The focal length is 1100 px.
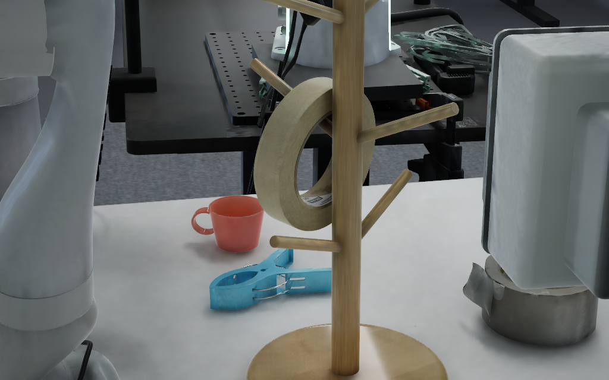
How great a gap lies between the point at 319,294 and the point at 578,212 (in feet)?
2.011

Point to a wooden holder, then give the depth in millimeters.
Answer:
(369, 354), 907 millimeters

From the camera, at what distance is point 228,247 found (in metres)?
1.118

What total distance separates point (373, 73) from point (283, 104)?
0.714 meters

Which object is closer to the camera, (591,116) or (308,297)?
(591,116)

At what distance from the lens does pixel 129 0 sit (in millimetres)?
1531

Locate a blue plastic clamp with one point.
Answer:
[273, 266]

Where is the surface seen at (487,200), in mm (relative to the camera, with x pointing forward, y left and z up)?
(486, -81, -5)

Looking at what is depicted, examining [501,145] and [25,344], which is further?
[25,344]

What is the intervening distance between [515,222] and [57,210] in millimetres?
339

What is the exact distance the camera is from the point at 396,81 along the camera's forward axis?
146.0 centimetres

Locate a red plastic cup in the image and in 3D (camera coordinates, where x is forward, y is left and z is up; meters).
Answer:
[245,228], at (1.107, 0.060, -0.039)

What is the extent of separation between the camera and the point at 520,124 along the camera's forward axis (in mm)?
442

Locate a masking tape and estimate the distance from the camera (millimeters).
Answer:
[307,97], 793 millimeters

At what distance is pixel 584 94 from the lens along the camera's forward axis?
43.0 cm

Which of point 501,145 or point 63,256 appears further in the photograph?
point 63,256

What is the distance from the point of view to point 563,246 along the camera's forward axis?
45.5 centimetres

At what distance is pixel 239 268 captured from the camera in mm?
1036

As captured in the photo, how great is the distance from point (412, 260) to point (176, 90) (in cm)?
59.4

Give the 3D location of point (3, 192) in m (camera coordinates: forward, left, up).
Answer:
(1.074, 0.295, -0.003)

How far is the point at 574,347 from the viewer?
94.6cm
